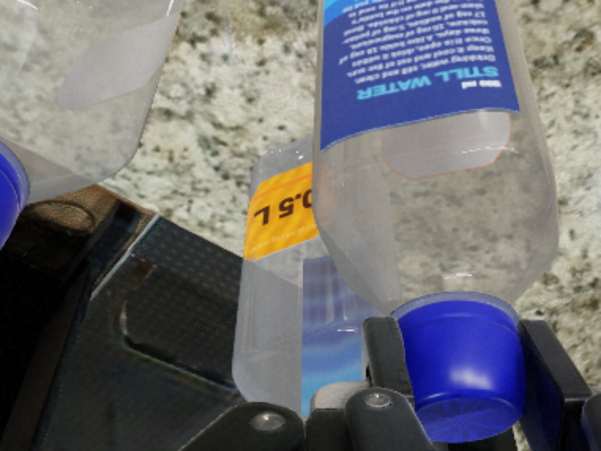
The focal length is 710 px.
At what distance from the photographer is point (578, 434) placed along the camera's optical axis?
122 millimetres

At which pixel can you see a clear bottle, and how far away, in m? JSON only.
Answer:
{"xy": [420, 29], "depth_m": 0.190}

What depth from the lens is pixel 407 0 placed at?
19.9cm

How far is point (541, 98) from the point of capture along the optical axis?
0.34 metres

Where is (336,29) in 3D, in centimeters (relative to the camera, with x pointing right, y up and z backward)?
(1.0, 5.6, -20.4)

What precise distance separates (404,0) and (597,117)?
0.18 meters

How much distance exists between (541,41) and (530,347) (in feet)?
0.69

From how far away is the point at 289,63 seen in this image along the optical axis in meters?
0.33

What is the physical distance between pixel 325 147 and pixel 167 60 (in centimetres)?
17.3

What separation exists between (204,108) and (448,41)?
182 mm

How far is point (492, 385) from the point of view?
14.4cm

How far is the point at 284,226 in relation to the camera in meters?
0.30

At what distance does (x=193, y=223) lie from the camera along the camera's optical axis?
39.2 cm

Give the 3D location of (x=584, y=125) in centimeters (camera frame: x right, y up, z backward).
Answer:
(14.1, 5.0, -34.5)

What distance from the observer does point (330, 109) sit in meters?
0.18

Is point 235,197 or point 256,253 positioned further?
point 235,197

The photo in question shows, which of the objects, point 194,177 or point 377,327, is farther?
point 194,177

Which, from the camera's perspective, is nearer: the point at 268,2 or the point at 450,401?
the point at 450,401
